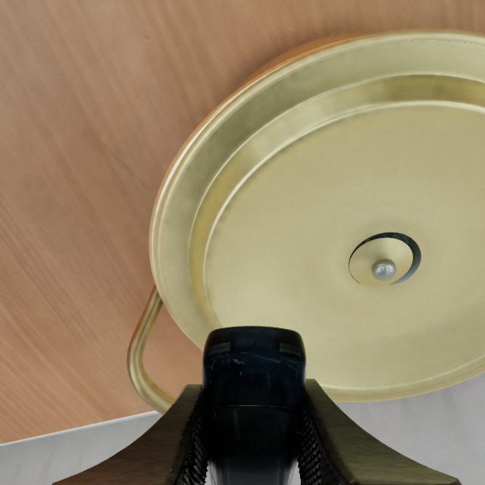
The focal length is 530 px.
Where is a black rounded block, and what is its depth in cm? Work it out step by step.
Pixel: (242, 434)
Endpoints: (204, 405), (302, 405)
Apparent size = 302 - 204 = 98 px
True size ~ 2.6 cm
Depth = focal length * true size / apparent size = 530 * 2.6 / 98 = 14.1 cm
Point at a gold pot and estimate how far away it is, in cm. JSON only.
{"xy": [148, 395], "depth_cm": 20.9}
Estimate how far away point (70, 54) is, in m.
0.22
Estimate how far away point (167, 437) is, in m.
0.12
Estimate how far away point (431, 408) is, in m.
0.31
